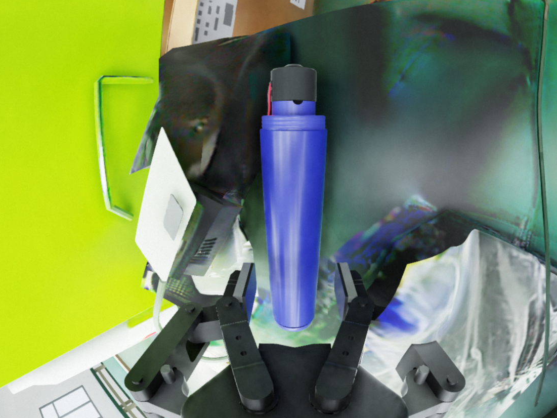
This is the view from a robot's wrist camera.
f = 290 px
Query: Along the viewing direction, how far away is the blue tube seen at (295, 211)? Answer in a sentence.
Result: Along the camera's viewing axis, the blue tube seen at (295, 211) is 16.6 centimeters out.
Query: Work out whether point (163, 65) or point (74, 355) is the more distant one. Answer in a sentence.
Result: Of point (163, 65) and point (74, 355), the camera is farther from point (74, 355).
Query: Checking: how far is the blue tube seen at (295, 211) from point (208, 413)? Answer in a sentence.
Result: A straight line from the blue tube seen at (295, 211) to point (208, 413) would be 11.4 centimeters long.
